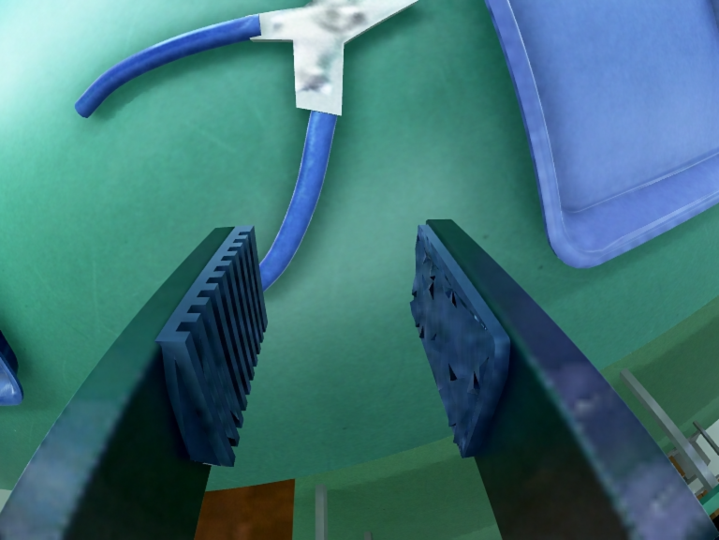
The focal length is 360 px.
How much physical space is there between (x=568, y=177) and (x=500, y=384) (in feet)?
0.426

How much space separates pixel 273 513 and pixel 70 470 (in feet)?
2.031

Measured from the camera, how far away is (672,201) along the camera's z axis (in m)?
0.124

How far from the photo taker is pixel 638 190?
0.134m

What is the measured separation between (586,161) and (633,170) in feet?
0.105

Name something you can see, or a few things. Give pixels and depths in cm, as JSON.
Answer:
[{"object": "blue-handled pliers", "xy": [311, 38], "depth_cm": 10.1}]

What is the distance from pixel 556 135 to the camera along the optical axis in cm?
12.4

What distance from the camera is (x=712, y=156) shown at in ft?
0.418

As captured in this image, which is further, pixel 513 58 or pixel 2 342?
pixel 2 342

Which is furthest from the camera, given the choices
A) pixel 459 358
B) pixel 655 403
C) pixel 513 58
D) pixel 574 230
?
pixel 655 403

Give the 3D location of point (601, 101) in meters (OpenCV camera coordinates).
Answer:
(0.104, -0.072, 0.118)

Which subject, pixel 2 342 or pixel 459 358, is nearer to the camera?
pixel 459 358

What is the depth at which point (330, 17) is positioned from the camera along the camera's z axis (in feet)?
0.323

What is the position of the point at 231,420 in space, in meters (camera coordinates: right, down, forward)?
(-0.019, 0.023, 0.049)

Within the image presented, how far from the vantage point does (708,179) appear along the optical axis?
122 mm

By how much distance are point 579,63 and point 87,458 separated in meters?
0.176

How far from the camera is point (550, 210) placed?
0.115 m

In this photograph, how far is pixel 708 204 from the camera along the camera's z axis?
0.118m
